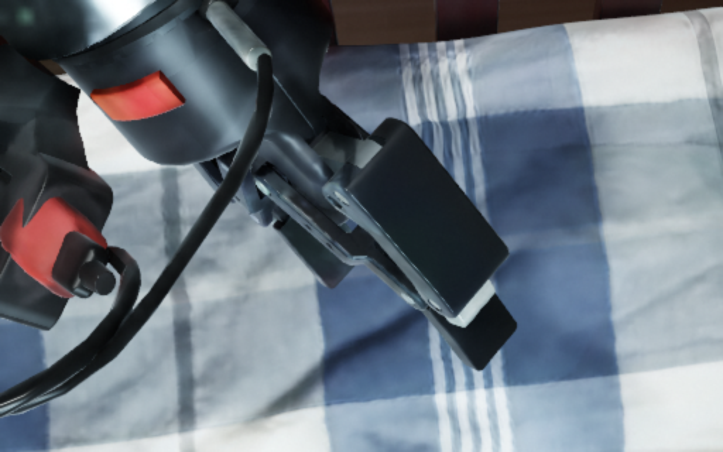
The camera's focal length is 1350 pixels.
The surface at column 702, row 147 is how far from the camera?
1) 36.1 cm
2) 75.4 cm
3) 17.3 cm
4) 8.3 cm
2)
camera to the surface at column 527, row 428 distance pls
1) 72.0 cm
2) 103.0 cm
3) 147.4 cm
1)
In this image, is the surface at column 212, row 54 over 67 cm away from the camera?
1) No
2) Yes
1)
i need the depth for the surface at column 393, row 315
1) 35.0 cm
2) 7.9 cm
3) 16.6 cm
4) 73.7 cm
4)
